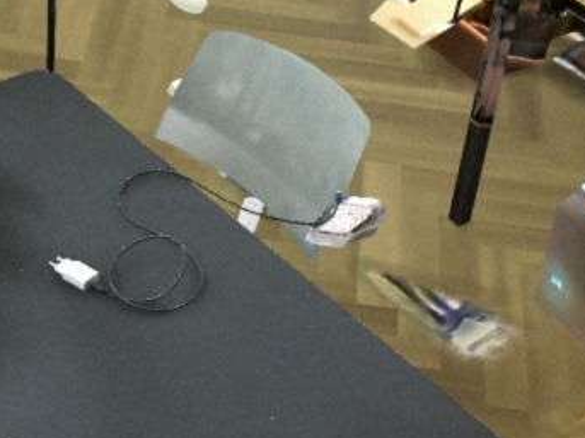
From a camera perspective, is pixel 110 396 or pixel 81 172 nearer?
pixel 110 396

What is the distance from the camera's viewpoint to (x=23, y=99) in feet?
10.764

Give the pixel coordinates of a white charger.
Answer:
(86, 275)

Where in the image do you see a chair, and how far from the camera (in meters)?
[297,174], 3.368 meters

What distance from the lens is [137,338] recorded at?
9.107 ft

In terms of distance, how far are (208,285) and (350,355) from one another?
0.912 ft

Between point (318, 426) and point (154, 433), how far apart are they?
0.834 ft

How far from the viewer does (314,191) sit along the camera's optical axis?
3331 millimetres

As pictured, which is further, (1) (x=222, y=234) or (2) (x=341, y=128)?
(2) (x=341, y=128)

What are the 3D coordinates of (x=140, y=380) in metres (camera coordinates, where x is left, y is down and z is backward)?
(0.238, 0.254, -2.697)

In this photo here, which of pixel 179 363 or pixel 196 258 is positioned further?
pixel 196 258

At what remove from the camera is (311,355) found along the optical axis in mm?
2791

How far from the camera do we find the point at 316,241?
317.4 cm

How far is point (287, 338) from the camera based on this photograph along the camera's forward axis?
110.95 inches

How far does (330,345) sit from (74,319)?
418 millimetres

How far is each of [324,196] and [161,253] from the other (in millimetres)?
464

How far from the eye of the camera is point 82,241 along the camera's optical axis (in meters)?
2.959

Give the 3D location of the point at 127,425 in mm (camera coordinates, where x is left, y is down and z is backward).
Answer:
(251, 314, -2616)

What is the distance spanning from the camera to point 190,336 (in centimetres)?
279.4
